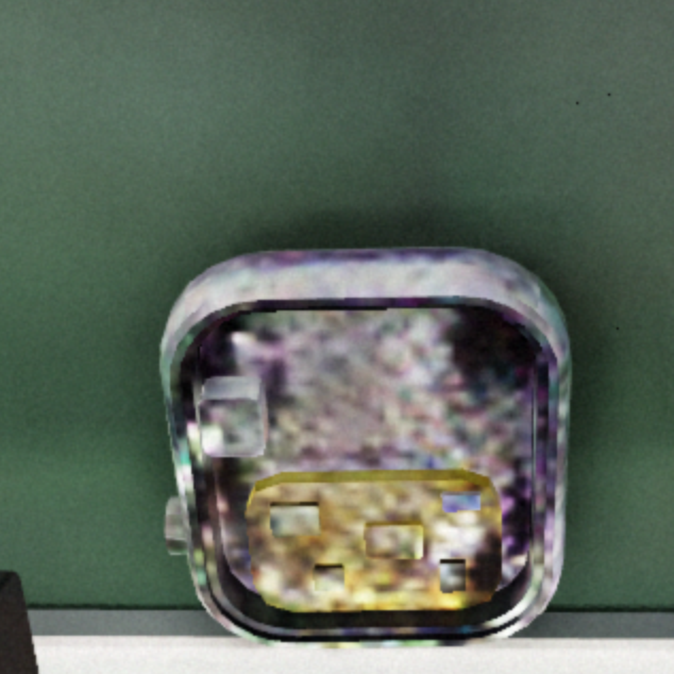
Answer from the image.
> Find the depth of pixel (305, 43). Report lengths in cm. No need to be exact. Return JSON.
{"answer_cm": 12}
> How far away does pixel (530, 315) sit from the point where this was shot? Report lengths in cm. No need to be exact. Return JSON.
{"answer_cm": 12}
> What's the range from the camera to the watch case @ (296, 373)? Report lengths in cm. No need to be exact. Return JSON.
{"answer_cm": 13}
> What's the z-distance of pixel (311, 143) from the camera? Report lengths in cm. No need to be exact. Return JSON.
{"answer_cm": 13}
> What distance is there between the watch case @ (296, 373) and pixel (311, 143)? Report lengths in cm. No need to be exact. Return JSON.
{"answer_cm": 2}
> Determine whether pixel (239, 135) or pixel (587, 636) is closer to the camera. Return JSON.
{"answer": "pixel (239, 135)"}
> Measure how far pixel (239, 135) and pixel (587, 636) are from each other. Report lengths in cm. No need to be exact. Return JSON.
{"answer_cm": 7}
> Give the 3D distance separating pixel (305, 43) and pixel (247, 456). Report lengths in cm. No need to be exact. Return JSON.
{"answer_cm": 4}
